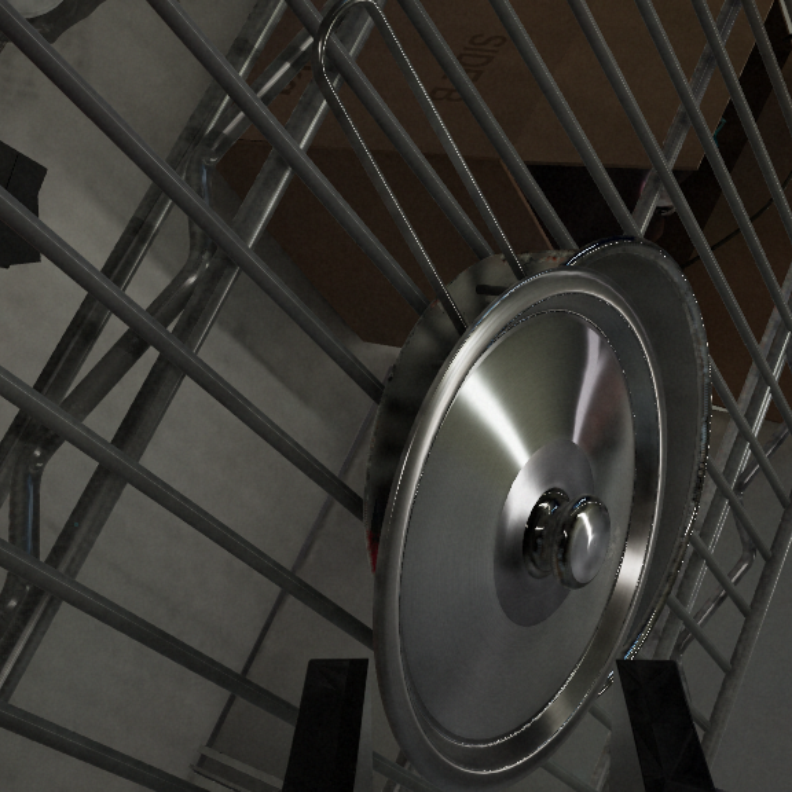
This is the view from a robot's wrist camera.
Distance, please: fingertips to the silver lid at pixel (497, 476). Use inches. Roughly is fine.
Distance from the claw tips to the silver lid at pixel (497, 476) is estimated at 3 inches.
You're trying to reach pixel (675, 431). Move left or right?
With respect to the fingers, pixel (675, 431) is located on the right.
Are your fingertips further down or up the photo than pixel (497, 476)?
The fingertips are further down in the photo.
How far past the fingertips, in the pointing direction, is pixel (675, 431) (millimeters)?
Only counting the approach direction, pixel (675, 431) is forward of the fingertip plane by 148 millimeters.
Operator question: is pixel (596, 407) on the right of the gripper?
Yes.
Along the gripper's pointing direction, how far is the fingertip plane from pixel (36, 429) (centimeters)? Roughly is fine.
Moving straight along its axis, the tool tip reaches the level of pixel (36, 429) after 6 centimeters.
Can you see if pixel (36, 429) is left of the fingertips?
Yes.
